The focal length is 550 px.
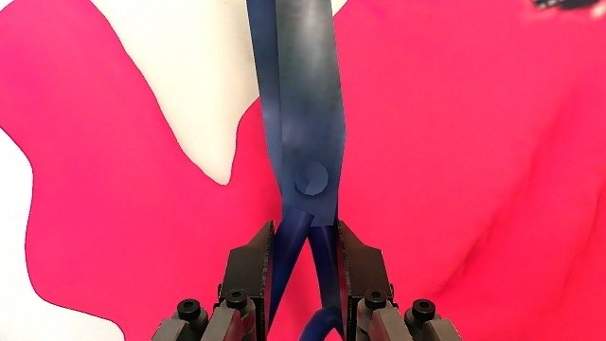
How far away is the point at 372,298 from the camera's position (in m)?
0.150

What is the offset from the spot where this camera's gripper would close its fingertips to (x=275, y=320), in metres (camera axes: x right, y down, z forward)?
(-0.015, 0.057, 0.068)

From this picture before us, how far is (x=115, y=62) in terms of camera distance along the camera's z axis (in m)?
0.299

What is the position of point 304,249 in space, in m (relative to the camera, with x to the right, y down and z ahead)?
(0.001, 0.042, 0.288)

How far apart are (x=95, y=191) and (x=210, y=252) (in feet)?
0.231

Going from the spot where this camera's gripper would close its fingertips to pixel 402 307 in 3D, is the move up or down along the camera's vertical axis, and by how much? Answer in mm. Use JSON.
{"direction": "down", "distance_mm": 49}

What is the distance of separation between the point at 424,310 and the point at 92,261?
20.6 centimetres

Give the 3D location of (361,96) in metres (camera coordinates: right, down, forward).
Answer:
(0.032, -0.041, 0.299)

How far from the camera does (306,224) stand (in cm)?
21.0

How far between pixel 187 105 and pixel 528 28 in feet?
0.631

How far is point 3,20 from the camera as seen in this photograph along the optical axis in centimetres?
30.3

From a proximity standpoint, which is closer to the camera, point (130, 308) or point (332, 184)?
point (332, 184)

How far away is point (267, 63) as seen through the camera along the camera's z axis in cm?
21.5

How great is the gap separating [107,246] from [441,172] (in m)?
0.184

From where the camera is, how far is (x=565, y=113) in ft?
0.959

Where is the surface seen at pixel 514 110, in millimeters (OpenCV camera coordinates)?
(113, -32, 293)

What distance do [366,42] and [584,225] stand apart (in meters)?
0.149

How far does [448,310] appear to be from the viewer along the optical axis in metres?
0.288

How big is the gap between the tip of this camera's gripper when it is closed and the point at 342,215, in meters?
0.073

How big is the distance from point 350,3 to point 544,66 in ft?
0.365

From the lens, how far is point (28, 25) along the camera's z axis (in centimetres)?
30.0

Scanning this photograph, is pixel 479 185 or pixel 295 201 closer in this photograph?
pixel 295 201

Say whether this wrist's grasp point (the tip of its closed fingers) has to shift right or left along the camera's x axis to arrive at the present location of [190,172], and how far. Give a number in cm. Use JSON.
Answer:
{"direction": "left", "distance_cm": 6.2}

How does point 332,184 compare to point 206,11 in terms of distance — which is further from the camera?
point 206,11

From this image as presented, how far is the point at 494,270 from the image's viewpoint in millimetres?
289
